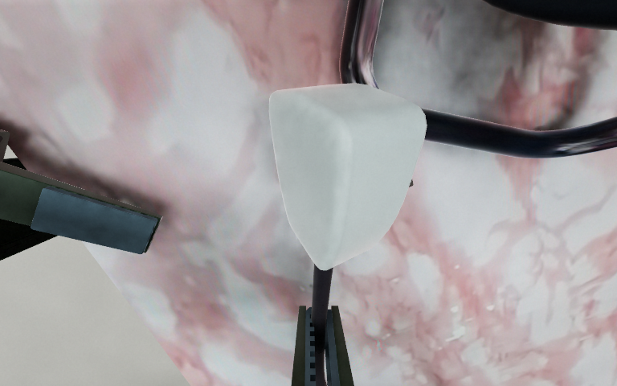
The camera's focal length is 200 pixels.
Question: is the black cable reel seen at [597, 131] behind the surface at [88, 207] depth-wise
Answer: Yes.

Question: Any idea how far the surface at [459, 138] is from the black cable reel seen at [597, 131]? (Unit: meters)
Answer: 0.081 m.

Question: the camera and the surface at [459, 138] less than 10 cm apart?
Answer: No.

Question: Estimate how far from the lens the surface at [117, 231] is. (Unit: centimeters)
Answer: 10.7 cm.

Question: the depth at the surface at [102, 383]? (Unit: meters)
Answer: 1.077 m.

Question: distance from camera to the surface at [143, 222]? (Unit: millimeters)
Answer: 109 mm.

